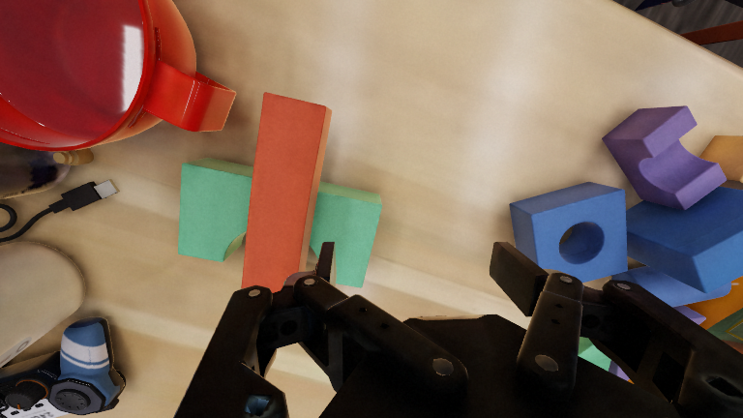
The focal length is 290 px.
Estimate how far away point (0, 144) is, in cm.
18.6
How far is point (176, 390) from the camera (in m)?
0.308
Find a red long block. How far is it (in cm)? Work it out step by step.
Pixel: (281, 239)
Opposite edges: (250, 189), (316, 199)
Apparent span = √((316 - 250)² + (199 - 189)²) = 67 px
True span ≈ 4.5 cm
Distance from the camera = focal length · true span / apparent span = 290 · 4.5 / 67 = 19.5 cm
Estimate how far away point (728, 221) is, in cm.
20.6
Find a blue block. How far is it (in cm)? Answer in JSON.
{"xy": [601, 236], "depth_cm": 23.9}
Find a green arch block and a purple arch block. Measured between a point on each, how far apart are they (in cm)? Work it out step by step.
Green arch block: pixel (222, 233), depth ≈ 22.4 cm
Purple arch block: pixel (656, 152), depth ≈ 21.7 cm
Difference in the image plane ≈ 33.9 cm
Depth difference = 22.4 - 21.7 = 0.7 cm
Distance = √(difference in the image plane² + depth difference²) = √(33.9² + 0.7²) = 33.9 cm
